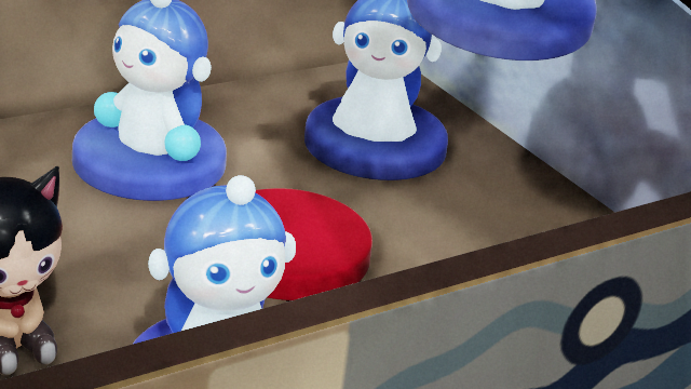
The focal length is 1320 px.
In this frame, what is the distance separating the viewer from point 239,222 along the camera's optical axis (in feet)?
0.91

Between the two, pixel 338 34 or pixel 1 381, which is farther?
pixel 338 34

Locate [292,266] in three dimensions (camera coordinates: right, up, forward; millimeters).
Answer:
(-14, -18, 338)

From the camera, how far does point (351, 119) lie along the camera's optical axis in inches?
15.85

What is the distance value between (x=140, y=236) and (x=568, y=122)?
13.7 centimetres

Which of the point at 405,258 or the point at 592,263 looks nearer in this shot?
the point at 592,263

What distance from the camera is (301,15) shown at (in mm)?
448

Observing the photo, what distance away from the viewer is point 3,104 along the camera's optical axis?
40.4 cm

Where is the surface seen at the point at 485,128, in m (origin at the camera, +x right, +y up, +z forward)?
(0.046, 0.022, 0.436)

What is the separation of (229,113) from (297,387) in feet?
0.65

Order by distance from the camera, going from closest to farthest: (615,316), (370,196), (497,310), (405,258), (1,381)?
(1,381) < (497,310) < (615,316) < (405,258) < (370,196)

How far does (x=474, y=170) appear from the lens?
41.0cm

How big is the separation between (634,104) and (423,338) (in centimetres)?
15.4

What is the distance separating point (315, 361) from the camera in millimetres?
240

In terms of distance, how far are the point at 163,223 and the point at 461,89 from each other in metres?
0.13

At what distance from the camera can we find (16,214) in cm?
28.8

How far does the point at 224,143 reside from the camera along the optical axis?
39.4cm
